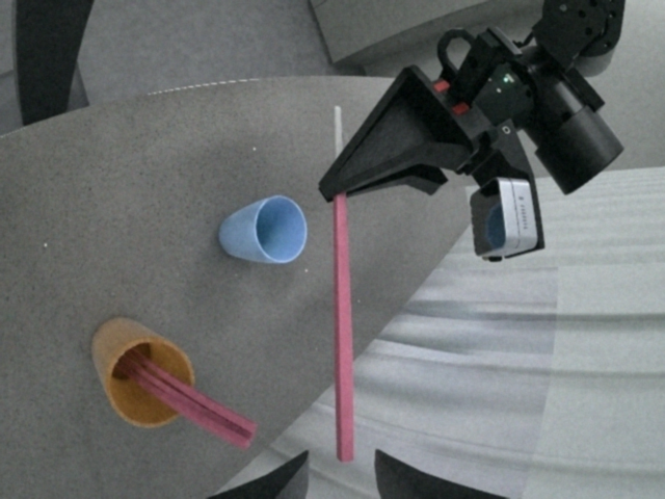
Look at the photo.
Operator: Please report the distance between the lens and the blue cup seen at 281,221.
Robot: ~42.5 cm
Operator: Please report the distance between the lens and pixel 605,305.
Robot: ~51.0 cm
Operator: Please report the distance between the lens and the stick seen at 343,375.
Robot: ~16.1 cm
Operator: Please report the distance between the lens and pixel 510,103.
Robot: ~17.0 cm
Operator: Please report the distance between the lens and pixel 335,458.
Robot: ~45.6 cm
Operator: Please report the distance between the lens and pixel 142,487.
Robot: ~30.0 cm
